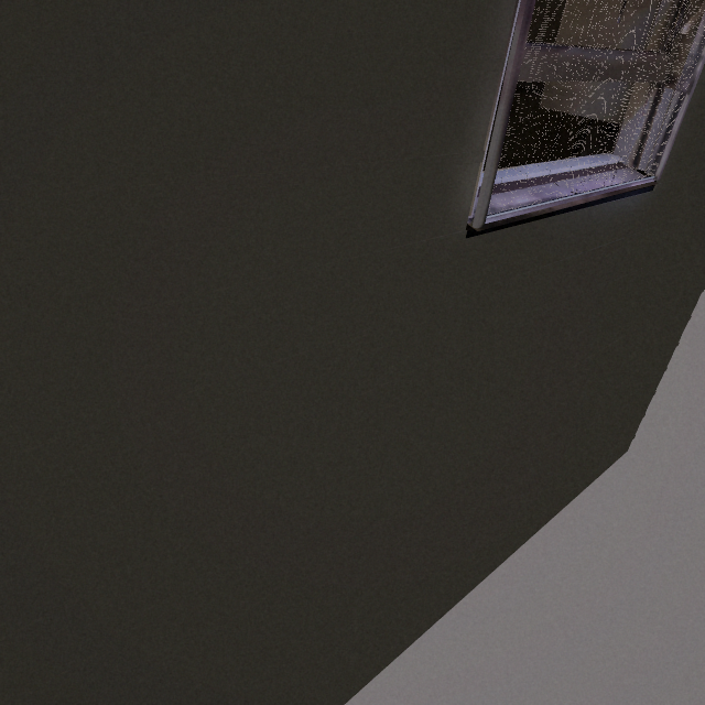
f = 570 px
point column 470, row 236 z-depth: 3.7 feet
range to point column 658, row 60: 4.9 feet
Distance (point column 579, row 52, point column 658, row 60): 1.4 feet
